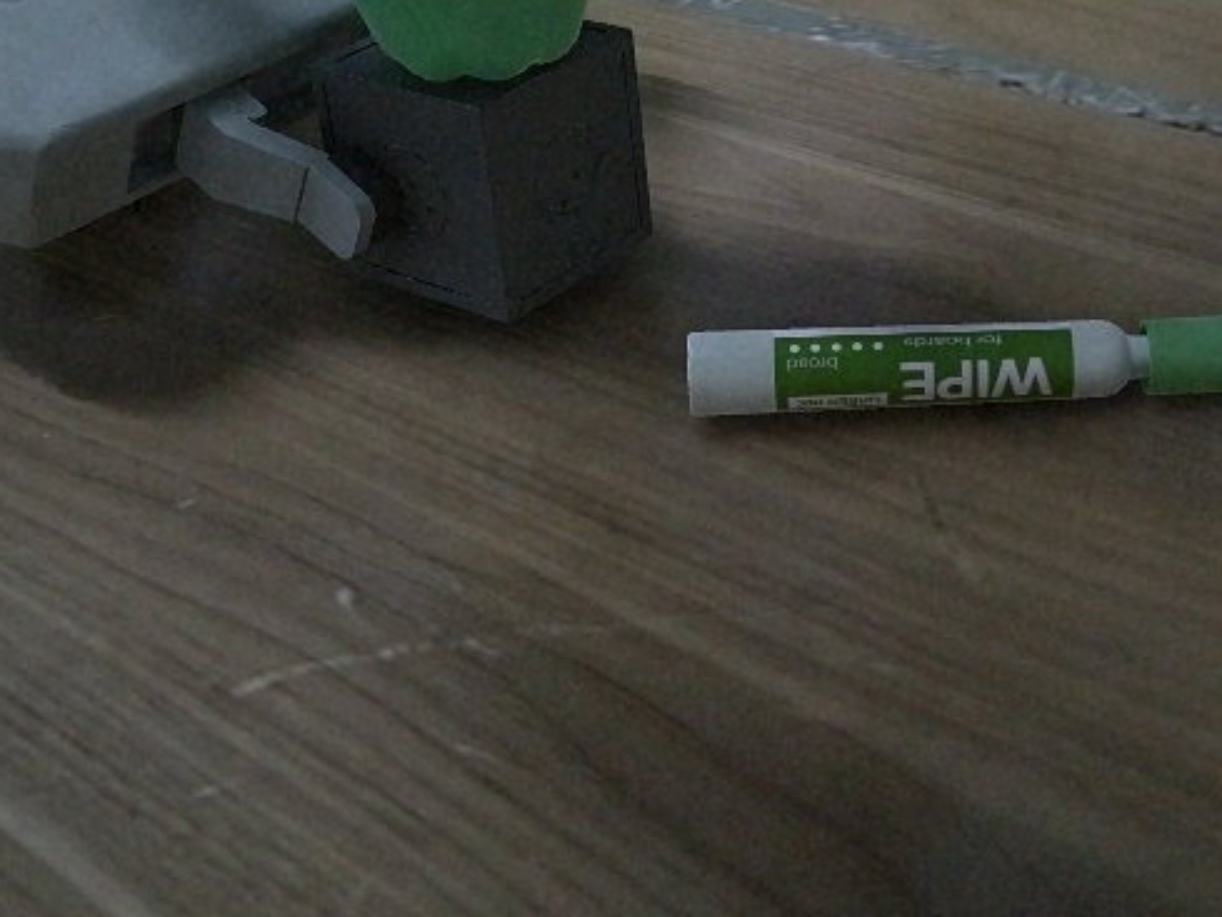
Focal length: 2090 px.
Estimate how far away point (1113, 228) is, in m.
0.521
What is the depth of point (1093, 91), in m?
0.596
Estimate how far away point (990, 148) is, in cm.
56.7
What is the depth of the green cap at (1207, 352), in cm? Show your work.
True span ≈ 1.6 cm
Endpoints: (1206, 317), (1209, 392)
Span in the image = sqrt((1209 - 1206)^2 + (392 - 317)^2) = 75 px
Distance from the camera = focal length * true span / span in the image = 2090 * 1.6 / 75 = 44.6 cm
